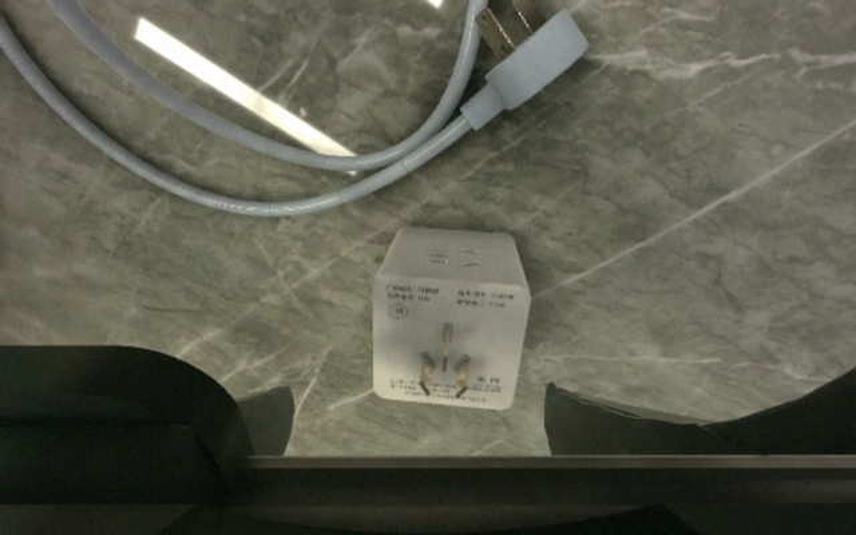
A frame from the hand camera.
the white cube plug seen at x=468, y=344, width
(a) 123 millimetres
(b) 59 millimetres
(b) 59 millimetres
